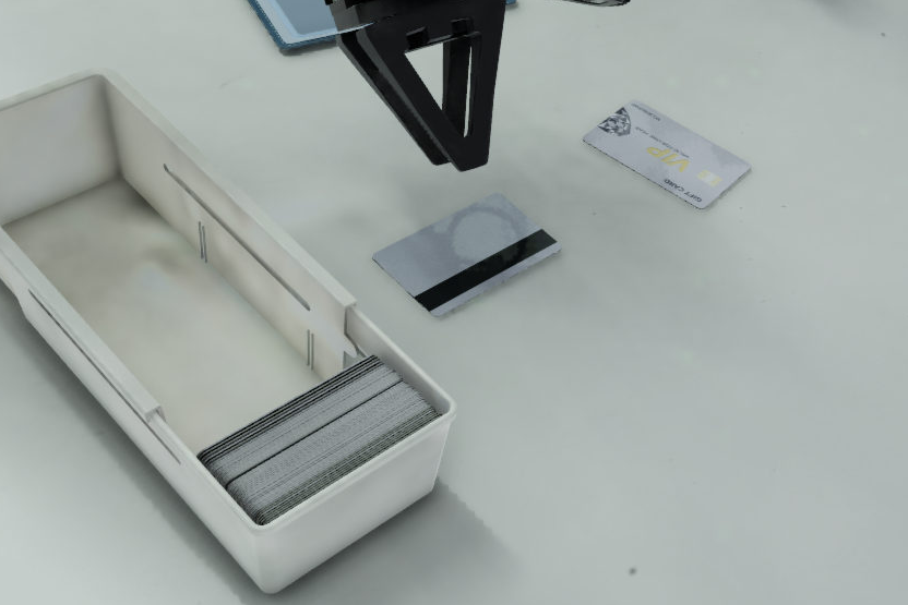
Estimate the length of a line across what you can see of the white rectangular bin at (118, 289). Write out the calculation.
True span ≈ 10.8 cm
Opposite edges: (86, 386), (275, 223)
Apparent span = √((275 - 86)² + (386 - 223)²) = 250 px
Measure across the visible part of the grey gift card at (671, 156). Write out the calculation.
True span ≈ 8.5 cm
Opposite edges: (605, 119), (727, 188)
Apparent span = √((727 - 605)² + (188 - 119)²) = 140 px
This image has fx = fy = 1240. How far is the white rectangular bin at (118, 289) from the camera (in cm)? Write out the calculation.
Distance from the camera = focal length × true span / apparent span = 1240 × 10.8 / 250 = 53.6 cm
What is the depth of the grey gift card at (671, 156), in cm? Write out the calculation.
Distance from the camera = focal length × true span / apparent span = 1240 × 8.5 / 140 = 75.3 cm
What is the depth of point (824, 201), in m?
0.71
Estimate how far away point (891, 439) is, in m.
0.60
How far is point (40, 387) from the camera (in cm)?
55.3
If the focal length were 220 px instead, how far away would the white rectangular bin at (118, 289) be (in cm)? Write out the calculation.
Distance from the camera = focal length × true span / apparent span = 220 × 10.8 / 250 = 9.5 cm
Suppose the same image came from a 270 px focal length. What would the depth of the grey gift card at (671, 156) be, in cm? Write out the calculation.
Distance from the camera = focal length × true span / apparent span = 270 × 8.5 / 140 = 16.4 cm
